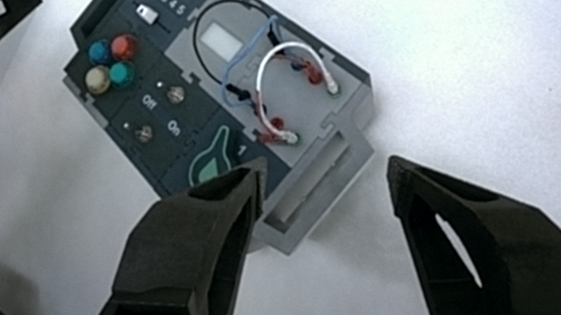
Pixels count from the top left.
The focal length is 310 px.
What planar move lines the claw up with the surface at (210,21), no forward motion? Answer in mm. Reply in plain English. Move 119 millimetres to the left and 37 millimetres up to align with the surface at (210,21).
What planar move lines the claw up with the surface at (143,186), no forward motion? Answer in mm. Reply in plain English. Move 235 millimetres to the left and 173 millimetres down to align with the surface at (143,186).
What planar move lines the claw up with the surface at (504,188), no forward motion? Answer in mm. Reply in plain English. Move 184 millimetres to the right and 104 millimetres down to align with the surface at (504,188).
Tool tip moves 600 millimetres along its heading. Still short of the surface at (210,21) afterwards? No.
Camera-to-surface at (143,186) range? Answer in mm. Reply in plain English. Approximately 422 millimetres.
What's the approach-axis offset to the surface at (504,188) from the fingertips? Answer in mm. Reply in plain English. About 133 millimetres along the axis.
